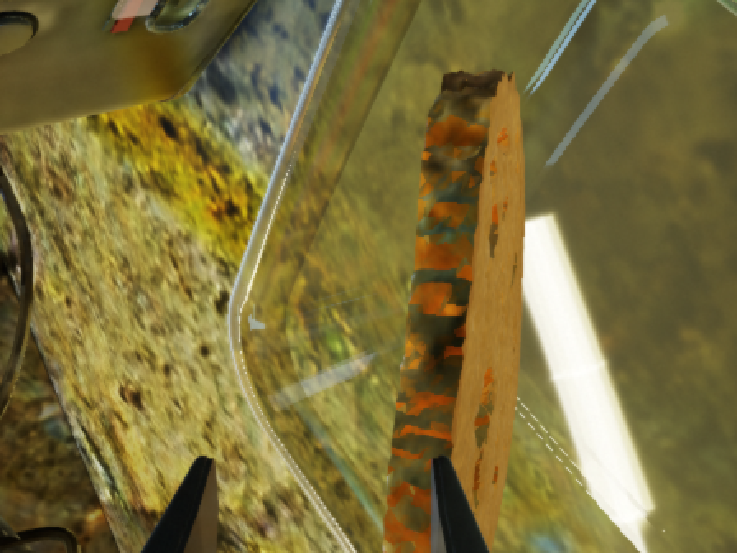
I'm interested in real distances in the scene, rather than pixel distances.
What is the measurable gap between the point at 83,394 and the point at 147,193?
21.6 centimetres

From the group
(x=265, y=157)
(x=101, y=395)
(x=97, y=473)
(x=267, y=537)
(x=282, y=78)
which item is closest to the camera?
(x=282, y=78)

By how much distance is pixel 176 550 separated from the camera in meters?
0.117

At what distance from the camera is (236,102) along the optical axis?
11.27 inches

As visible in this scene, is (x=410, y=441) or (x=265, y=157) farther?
(x=265, y=157)

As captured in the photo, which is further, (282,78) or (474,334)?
(282,78)

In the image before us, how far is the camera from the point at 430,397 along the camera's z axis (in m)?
0.137

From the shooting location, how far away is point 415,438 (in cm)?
13.9

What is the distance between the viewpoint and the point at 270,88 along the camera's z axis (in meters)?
0.268

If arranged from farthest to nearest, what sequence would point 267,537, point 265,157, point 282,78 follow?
1. point 267,537
2. point 265,157
3. point 282,78

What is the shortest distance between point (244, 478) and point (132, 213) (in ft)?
0.446

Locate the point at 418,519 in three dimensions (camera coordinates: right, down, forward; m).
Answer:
(0.009, 0.042, 0.140)

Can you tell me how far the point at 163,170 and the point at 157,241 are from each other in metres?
0.041

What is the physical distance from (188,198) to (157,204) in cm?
3.0

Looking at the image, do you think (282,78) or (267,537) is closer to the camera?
(282,78)

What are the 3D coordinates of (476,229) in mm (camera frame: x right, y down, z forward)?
(18, -8, 134)

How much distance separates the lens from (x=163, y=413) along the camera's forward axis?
1.418ft

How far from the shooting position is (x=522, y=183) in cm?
18.3

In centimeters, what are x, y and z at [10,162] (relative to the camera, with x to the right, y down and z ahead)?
(-21.5, -6.9, 48.4)

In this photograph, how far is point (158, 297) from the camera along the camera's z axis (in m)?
0.389

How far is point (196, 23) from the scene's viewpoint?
22.3 centimetres

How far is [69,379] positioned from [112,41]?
37.3 centimetres

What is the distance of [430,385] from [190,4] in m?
0.126
